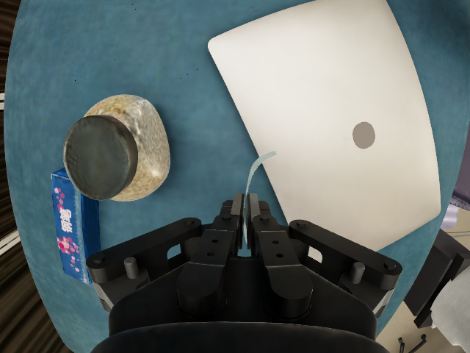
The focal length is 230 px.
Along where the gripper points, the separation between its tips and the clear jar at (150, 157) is 30 mm.
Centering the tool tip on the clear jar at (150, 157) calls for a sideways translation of 76 mm to the left.
